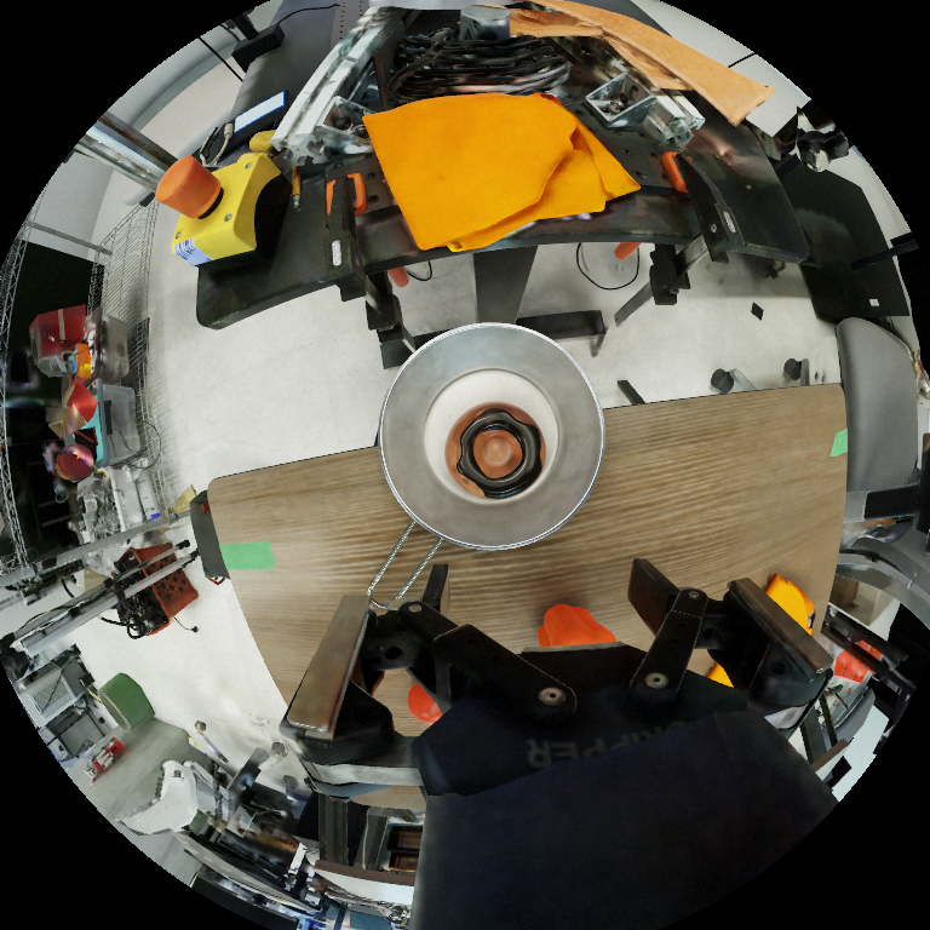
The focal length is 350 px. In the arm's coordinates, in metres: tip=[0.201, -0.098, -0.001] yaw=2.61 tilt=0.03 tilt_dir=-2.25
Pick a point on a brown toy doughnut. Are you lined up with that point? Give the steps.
Brown toy doughnut: at (483, 468)
Where the gripper would land: (528, 542)
Offset right in the image ≈ -0.028 m
Offset up in the image ≈ 0.046 m
Image right, in the arm's axes = (cos(yaw), sin(yaw)) = (cos(2.61), sin(2.61)) = (-0.862, 0.507)
Image up, in the arm's axes = (-sin(yaw), cos(yaw)) = (-0.507, -0.862)
Move = offset right · image right + offset up · image up = -0.028 · (-0.862, 0.507) + 0.046 · (-0.507, -0.862) = (0.001, -0.054) m
Goal = tip + move = (0.201, -0.098) + (0.001, -0.054) = (0.202, -0.152) m
Length of the move = √(0.001² + (-0.054)²) = 0.054 m
Lined up (within 0.02 m)? 0.054 ≥ 0.02, so no
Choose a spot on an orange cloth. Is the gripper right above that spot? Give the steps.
Orange cloth: at (495, 142)
Where the gripper would land: (528, 542)
Offset right in the image ≈ -0.018 m
Offset up in the image ≈ 0.275 m
Image right, in the arm's axes = (cos(yaw), sin(yaw)) = (cos(2.61), sin(2.61)) = (-0.862, 0.507)
Image up, in the arm's axes = (-sin(yaw), cos(yaw)) = (-0.507, -0.862)
Move = offset right · image right + offset up · image up = -0.018 · (-0.862, 0.507) + 0.275 · (-0.507, -0.862) = (-0.124, -0.246) m
Goal = tip + move = (0.201, -0.098) + (-0.124, -0.246) = (0.077, -0.344) m
Length of the move = √((-0.124)² + (-0.246)²) = 0.275 m
Lined up (within 0.02 m)? 0.275 ≥ 0.02, so no
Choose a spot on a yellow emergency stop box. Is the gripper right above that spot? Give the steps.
Yellow emergency stop box: at (253, 202)
Where the gripper would land: (528, 542)
Offset right in the image ≈ -0.191 m
Offset up in the image ≈ 0.239 m
Image right, in the arm's axes = (cos(yaw), sin(yaw)) = (cos(2.61), sin(2.61)) = (-0.862, 0.507)
Image up, in the arm's axes = (-sin(yaw), cos(yaw)) = (-0.507, -0.862)
Move = offset right · image right + offset up · image up = -0.191 · (-0.862, 0.507) + 0.239 · (-0.507, -0.862) = (0.043, -0.303) m
Goal = tip + move = (0.201, -0.098) + (0.043, -0.303) = (0.244, -0.401) m
Length of the move = √(0.043² + (-0.303)²) = 0.306 m
Lined up (within 0.02 m)? 0.306 ≥ 0.02, so no
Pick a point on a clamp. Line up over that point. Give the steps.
Clamp: at (715, 237)
Where the gripper would land: (528, 542)
Offset right in the image ≈ 0.137 m
Offset up in the image ≈ 0.211 m
Image right, in the arm's axes = (cos(yaw), sin(yaw)) = (cos(2.61), sin(2.61)) = (-0.862, 0.507)
Image up, in the arm's axes = (-sin(yaw), cos(yaw)) = (-0.507, -0.862)
Move = offset right · image right + offset up · image up = 0.137 · (-0.862, 0.507) + 0.211 · (-0.507, -0.862) = (-0.225, -0.112) m
Goal = tip + move = (0.201, -0.098) + (-0.225, -0.112) = (-0.024, -0.210) m
Length of the move = √((-0.225)² + (-0.112)²) = 0.251 m
Lined up to begin with (within 0.02 m)? 0.251 ≥ 0.02, so no
